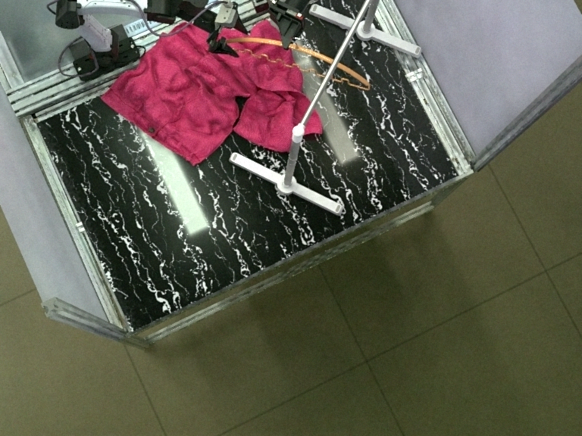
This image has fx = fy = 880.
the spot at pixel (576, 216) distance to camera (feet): 11.6
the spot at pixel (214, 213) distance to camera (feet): 8.8
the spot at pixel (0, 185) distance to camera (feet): 6.0
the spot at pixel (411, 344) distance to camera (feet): 11.2
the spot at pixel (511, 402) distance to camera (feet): 11.1
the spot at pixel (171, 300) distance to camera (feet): 8.6
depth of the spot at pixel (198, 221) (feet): 8.8
